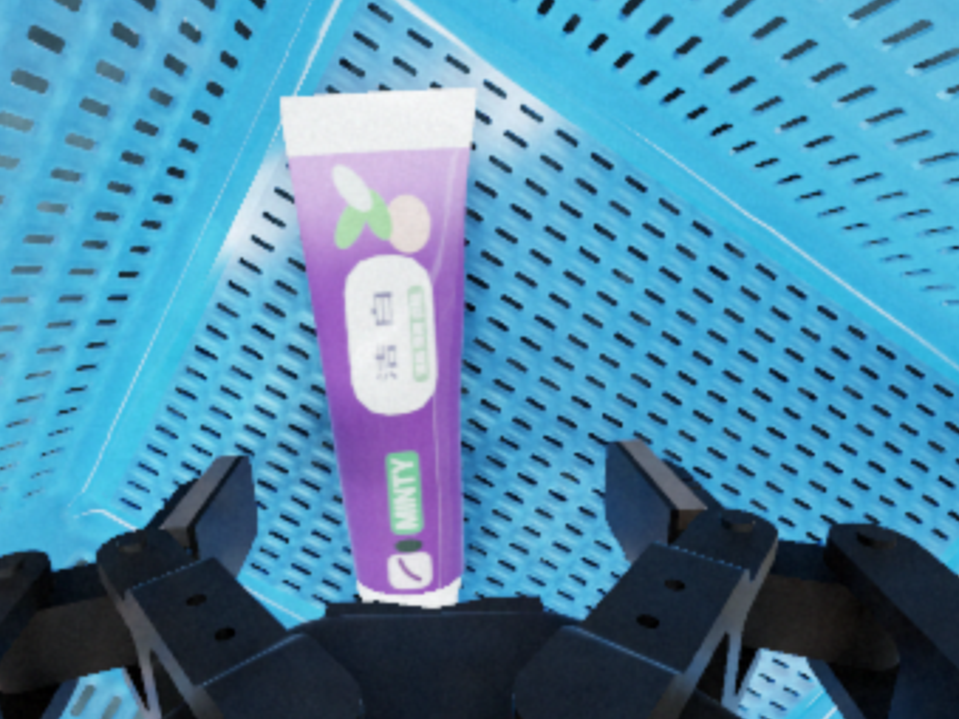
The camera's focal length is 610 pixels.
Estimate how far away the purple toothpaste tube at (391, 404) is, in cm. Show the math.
True size ≈ 13.7 cm
Edge pixels: (377, 94), (401, 593)
Apparent size = √((401 - 377)² + (593 - 94)²) = 500 px
Depth = focal length × true size / apparent size = 610 × 13.7 / 500 = 16.7 cm
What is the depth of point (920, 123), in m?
0.119
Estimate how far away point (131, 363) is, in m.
0.186
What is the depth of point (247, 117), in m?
0.165
